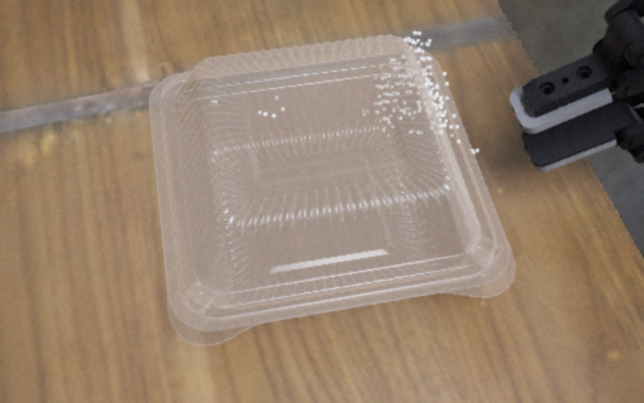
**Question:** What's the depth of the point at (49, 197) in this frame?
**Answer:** 38.5 cm from the camera.

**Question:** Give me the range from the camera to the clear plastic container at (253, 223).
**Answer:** 29.7 cm or so.

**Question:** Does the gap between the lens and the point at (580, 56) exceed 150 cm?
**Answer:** No.

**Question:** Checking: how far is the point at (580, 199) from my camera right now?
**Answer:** I'd estimate 39.1 cm.

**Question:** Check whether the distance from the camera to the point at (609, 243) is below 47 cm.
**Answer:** Yes.

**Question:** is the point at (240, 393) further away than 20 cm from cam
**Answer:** Yes.

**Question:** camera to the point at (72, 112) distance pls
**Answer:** Roughly 41.5 cm from the viewpoint.

